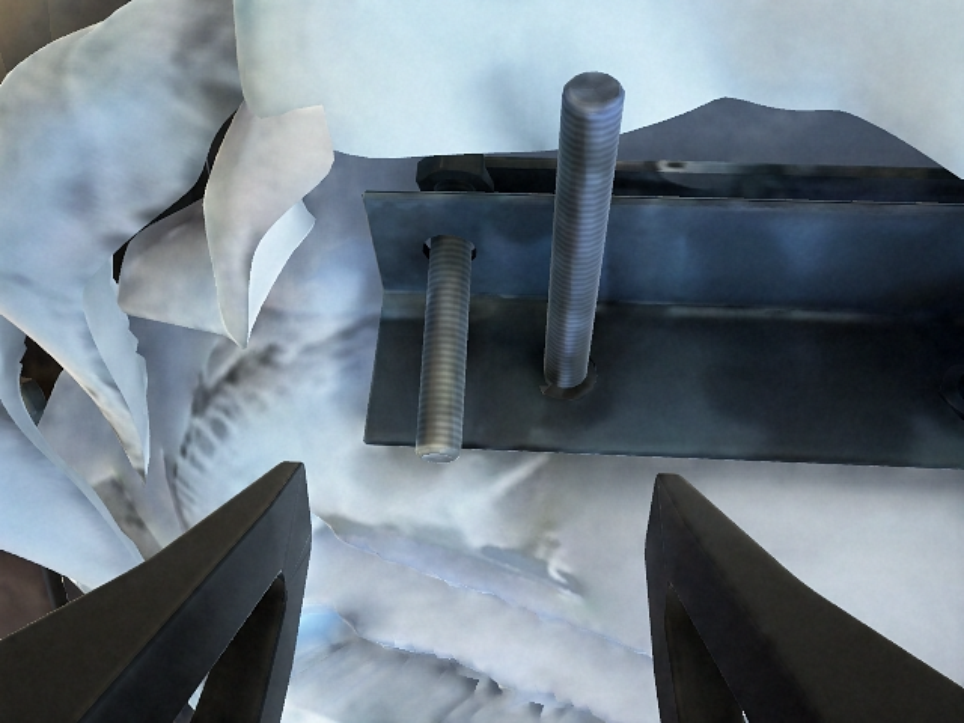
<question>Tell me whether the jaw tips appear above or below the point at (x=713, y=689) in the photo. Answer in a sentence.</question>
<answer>In the photo, the jaw tips are above the point at (x=713, y=689).</answer>
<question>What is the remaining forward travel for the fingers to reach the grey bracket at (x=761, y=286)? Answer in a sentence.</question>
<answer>The approach-axis offset between the TCP and the grey bracket is 57mm.</answer>
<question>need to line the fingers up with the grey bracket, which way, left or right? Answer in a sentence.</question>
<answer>To grasp the grey bracket, the jaws have to slide right.</answer>
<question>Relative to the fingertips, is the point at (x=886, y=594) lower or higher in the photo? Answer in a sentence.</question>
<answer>In the photo, the point at (x=886, y=594) appears lower than the fingertips.</answer>
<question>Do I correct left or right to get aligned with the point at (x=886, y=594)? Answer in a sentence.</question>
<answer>To reach the point at (x=886, y=594), the hand has to go right.</answer>
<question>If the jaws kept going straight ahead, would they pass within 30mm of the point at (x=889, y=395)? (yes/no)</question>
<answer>No.</answer>
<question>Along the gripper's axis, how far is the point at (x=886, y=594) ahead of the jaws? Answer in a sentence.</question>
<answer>Along where the gripper points, the separation between its tips and the point at (x=886, y=594) is 25mm.</answer>
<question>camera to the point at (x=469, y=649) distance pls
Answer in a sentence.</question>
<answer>The point at (x=469, y=649) appears at a camera distance of 189mm.</answer>
